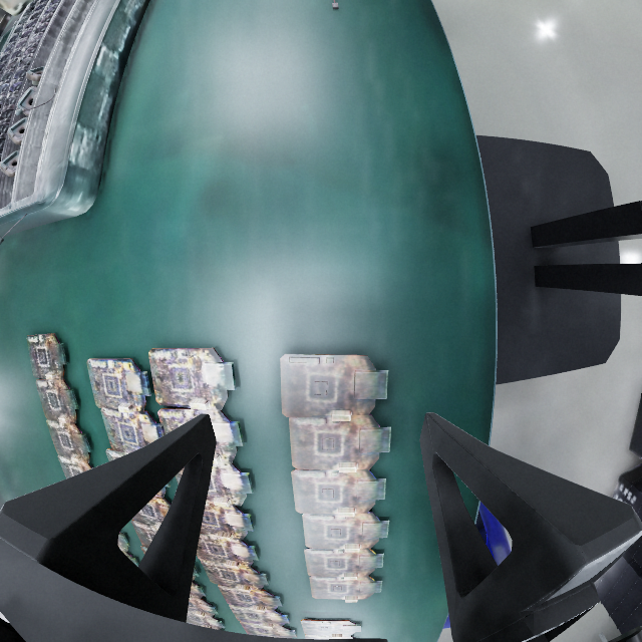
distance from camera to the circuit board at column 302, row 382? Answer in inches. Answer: The camera is 7.1in from the circuit board at column 302, row 382.
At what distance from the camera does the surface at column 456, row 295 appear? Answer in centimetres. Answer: 17.0cm from the camera.
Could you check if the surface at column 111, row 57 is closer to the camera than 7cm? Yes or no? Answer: No
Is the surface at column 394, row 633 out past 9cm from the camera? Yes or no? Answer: Yes
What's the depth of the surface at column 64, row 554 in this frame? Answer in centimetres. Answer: The camera is 2.9cm from the surface at column 64, row 554.
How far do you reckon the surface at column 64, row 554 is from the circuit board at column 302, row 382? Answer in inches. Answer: roughly 6.0in
